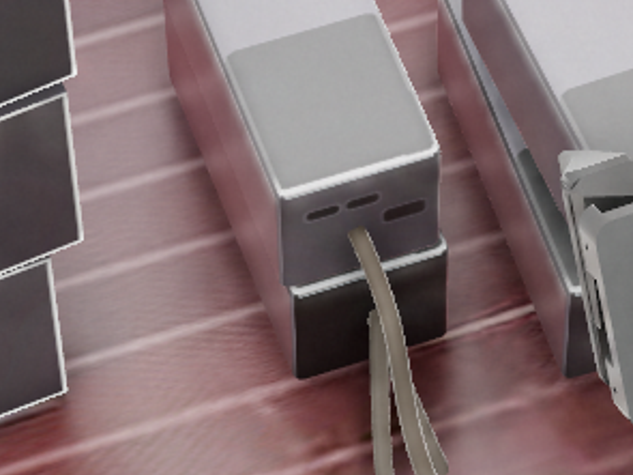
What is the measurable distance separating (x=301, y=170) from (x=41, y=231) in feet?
0.256

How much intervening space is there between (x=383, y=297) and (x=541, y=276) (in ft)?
0.215

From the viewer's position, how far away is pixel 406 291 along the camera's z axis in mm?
1226

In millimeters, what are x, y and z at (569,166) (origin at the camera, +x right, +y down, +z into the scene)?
(71, -20, 1121)

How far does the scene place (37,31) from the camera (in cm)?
110.7

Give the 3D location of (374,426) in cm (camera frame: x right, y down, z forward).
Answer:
(1.8, 5.7, 122.0)

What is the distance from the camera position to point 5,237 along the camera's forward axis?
117.0 centimetres

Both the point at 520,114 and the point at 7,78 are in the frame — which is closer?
the point at 7,78

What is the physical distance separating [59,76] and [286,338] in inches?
5.83

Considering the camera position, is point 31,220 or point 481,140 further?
point 481,140

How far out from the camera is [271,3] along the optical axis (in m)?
1.207

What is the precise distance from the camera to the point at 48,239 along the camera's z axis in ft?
3.874

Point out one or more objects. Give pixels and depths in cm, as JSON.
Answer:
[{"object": "grey power bank", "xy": [237, 7], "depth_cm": 120.6}]

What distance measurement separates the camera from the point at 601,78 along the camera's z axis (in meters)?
1.176

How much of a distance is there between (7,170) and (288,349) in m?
0.135

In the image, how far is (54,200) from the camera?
1.167m

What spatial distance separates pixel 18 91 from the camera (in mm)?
1124
